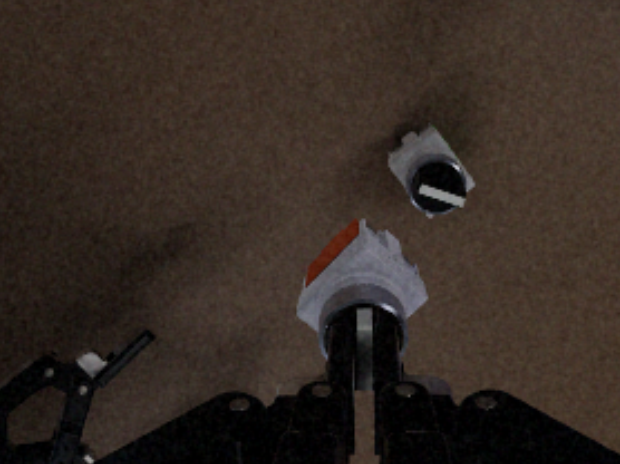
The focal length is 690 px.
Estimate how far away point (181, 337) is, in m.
0.41
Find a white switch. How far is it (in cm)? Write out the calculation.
Position in the image: (433, 161)
Opposite edges: (405, 191), (454, 156)
Span in pixels = sqrt((454 - 405)**2 + (191 - 156)**2) = 60 px
True span ~ 2.8 cm
Distance from the camera = focal length * true span / span in pixels = 690 * 2.8 / 60 = 32.2 cm
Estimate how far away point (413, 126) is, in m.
0.36
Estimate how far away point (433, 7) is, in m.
0.34
